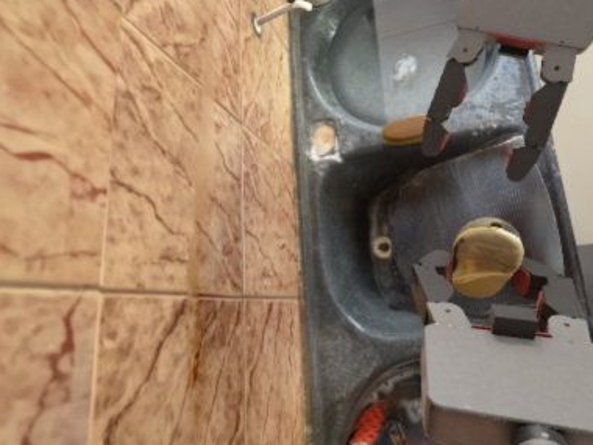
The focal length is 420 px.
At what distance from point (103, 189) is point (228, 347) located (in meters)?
0.327

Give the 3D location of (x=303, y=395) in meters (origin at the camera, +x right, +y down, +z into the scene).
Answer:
(0.015, 0.381, 0.945)

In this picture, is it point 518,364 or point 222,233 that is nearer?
point 518,364

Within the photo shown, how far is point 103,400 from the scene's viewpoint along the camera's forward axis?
0.410m

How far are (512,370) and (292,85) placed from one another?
892 millimetres

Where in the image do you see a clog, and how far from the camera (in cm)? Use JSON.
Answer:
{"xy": [478, 242], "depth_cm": 54.8}

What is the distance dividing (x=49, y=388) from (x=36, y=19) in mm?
324

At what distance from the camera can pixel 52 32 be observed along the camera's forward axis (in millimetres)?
386

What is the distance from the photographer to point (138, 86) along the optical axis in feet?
1.636

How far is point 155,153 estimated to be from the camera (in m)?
0.519

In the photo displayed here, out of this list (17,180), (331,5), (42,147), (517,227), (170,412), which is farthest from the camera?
(331,5)

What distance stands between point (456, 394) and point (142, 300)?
1.096 ft

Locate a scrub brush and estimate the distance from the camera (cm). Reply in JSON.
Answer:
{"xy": [404, 127], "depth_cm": 97.4}

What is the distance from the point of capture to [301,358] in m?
0.961

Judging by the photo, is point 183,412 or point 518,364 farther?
point 183,412

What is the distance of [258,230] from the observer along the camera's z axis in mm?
801

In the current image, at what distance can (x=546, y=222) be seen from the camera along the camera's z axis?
86.2cm

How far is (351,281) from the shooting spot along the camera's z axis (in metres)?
1.100

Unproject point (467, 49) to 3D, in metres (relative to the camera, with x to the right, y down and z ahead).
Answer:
(0.246, -0.251, 0.591)
